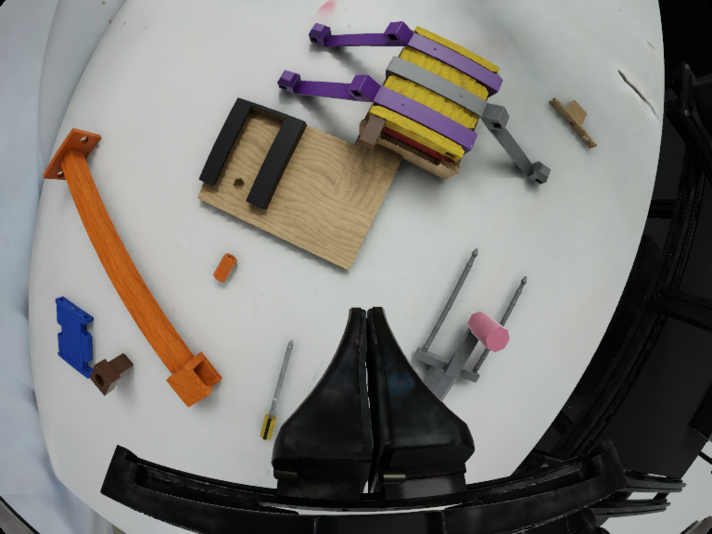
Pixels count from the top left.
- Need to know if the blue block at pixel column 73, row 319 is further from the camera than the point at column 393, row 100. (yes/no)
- yes
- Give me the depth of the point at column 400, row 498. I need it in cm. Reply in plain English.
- 6.3 centimeters or so.
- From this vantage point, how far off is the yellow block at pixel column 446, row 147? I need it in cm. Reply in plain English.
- I'd say 18.4 centimeters.
